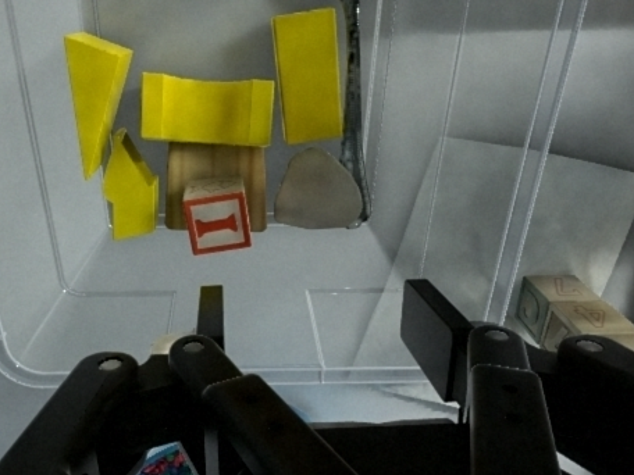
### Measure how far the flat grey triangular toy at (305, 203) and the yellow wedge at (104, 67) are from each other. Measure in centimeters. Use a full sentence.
A straight line from the flat grey triangular toy at (305, 203) to the yellow wedge at (104, 67) would be 12.4cm long.

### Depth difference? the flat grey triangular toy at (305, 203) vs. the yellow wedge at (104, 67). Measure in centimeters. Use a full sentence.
Subtracting the depth of the yellow wedge at (104, 67) from that of the flat grey triangular toy at (305, 203) gives 6.8cm.

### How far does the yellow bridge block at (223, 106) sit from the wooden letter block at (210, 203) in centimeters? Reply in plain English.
Straight-line distance, the wooden letter block at (210, 203) to the yellow bridge block at (223, 106): 4.9cm.

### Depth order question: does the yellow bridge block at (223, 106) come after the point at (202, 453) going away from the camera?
yes

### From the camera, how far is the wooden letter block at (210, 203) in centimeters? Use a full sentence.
The wooden letter block at (210, 203) appears at a camera distance of 25.0cm.

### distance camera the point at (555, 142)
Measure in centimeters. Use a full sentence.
The distance between the lens and the point at (555, 142) is 31.0cm.

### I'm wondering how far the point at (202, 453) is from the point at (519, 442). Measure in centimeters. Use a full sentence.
The distance separating the point at (519, 442) and the point at (202, 453) is roughly 6.7cm.

